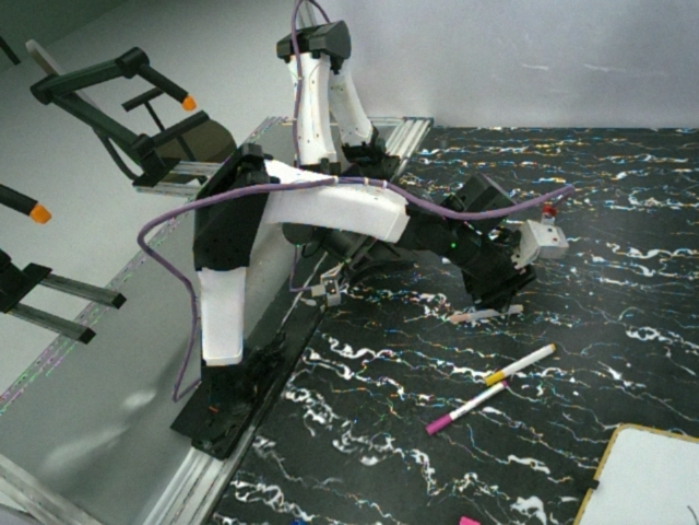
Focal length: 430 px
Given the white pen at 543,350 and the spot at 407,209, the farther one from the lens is the white pen at 543,350.
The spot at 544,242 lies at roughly 58.5 cm from the camera.
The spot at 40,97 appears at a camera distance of 122.4 cm.
